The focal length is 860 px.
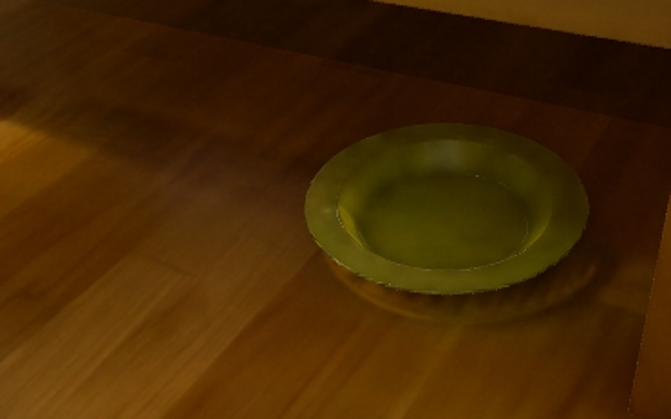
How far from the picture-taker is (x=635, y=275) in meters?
0.519

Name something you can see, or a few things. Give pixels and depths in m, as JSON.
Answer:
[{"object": "green plate", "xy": [465, 181], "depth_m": 0.601}]

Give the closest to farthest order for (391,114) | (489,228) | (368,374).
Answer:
(368,374), (489,228), (391,114)

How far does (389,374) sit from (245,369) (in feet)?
0.268

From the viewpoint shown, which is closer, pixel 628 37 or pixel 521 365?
pixel 628 37

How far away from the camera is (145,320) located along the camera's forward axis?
51.9cm

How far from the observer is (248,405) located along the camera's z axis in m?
0.459

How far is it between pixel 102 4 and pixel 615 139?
1.844ft

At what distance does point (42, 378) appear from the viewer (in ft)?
1.595

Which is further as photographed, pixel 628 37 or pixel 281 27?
pixel 281 27

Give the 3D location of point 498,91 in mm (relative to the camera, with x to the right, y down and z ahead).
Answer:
(132, -96, 707)

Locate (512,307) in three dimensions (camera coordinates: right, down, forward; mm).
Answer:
(104, 58, 504)

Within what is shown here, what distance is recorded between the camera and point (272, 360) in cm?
48.4

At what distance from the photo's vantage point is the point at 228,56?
2.608 feet

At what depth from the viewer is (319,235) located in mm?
532

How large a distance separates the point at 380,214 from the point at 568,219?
12.3cm

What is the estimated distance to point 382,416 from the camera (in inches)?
17.59
